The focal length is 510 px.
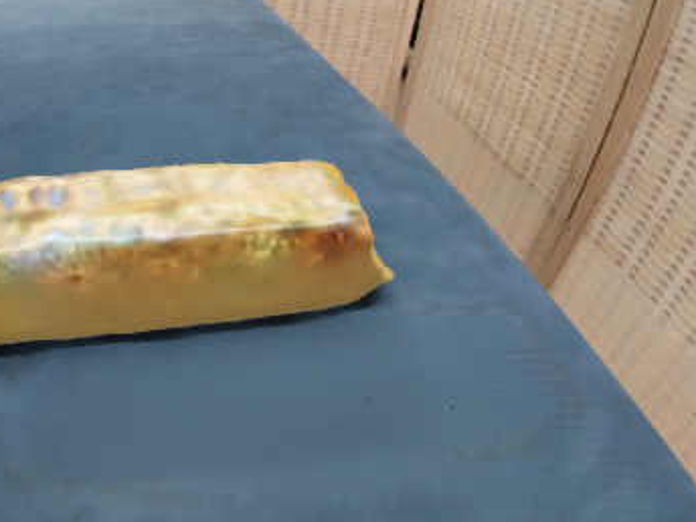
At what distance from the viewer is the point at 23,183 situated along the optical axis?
0.539 ft

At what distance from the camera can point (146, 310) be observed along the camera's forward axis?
17.2 centimetres

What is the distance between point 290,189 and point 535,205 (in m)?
0.540

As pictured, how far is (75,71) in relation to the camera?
1.240ft

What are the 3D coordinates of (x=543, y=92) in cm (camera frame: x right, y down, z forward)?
(26.3, -21.9, 61.9)

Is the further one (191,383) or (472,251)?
(472,251)

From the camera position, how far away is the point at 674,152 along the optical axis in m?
0.447

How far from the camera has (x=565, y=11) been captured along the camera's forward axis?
55.5 cm

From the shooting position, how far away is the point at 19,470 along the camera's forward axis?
0.424 ft

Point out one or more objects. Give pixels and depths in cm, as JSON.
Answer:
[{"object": "golden snack package", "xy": [219, 237], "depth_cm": 16.8}]

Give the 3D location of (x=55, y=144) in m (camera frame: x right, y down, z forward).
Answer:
(-0.185, -0.072, 0.280)

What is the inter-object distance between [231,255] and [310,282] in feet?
0.115

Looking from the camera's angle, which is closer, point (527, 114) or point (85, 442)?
point (85, 442)

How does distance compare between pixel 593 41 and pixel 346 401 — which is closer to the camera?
pixel 346 401

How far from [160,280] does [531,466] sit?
0.486ft

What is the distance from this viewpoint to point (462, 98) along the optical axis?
79.2cm

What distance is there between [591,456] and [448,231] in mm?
145

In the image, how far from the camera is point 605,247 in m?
0.548
